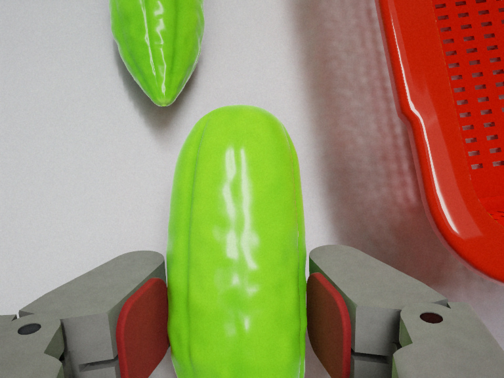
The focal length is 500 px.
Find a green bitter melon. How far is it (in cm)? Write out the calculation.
Position in the image: (262, 248)
Edge pixels: (166, 242), (305, 240)
Apparent size = √((305 - 166)² + (242 - 240)²) = 139 px
Actual size ≈ 4.9 cm
Distance = focal length × actual size / apparent size = 500 × 4.9 / 139 = 17.6 cm
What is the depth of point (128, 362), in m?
0.155
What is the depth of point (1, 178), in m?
0.275
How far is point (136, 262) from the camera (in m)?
0.180
